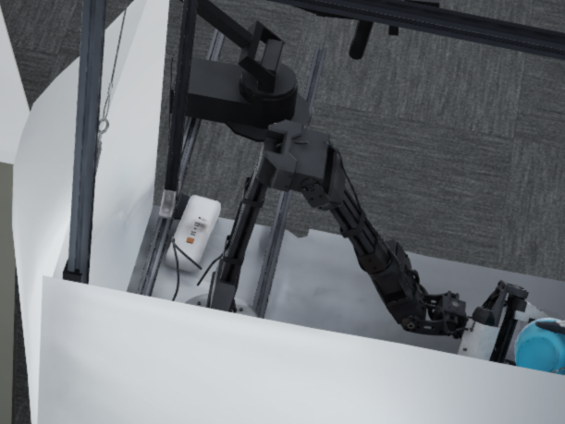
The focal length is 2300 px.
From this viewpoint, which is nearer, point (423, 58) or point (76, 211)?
point (76, 211)

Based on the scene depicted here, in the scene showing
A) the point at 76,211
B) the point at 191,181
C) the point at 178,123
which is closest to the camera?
the point at 76,211

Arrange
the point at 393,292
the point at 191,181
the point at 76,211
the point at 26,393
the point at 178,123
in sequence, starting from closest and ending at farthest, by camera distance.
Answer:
the point at 76,211 → the point at 393,292 → the point at 178,123 → the point at 26,393 → the point at 191,181

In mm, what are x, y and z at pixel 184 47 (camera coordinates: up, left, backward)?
(239, 143, -3341)

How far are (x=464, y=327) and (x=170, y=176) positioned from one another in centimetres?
58.4

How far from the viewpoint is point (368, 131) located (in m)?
4.885

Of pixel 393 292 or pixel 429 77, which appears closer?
pixel 393 292

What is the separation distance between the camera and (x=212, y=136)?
4.826m

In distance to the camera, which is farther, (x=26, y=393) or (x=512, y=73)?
(x=512, y=73)

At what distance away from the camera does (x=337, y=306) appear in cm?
346.0

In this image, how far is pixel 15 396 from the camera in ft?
13.396

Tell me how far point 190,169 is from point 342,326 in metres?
1.369

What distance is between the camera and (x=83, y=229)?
2.576m

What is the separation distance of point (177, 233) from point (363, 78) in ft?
5.191

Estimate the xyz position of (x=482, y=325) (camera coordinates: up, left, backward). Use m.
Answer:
(-0.154, -0.270, -3.101)

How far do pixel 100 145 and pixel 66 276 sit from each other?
0.155 m

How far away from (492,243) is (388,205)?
0.228 meters

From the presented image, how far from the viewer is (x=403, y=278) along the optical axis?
3.158 m

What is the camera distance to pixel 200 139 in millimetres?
4814

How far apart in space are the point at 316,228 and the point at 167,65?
1.892ft

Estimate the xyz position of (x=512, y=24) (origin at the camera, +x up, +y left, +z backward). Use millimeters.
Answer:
(189, -232, -2311)

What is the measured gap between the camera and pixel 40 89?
488.2cm

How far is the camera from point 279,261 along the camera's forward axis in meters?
3.517
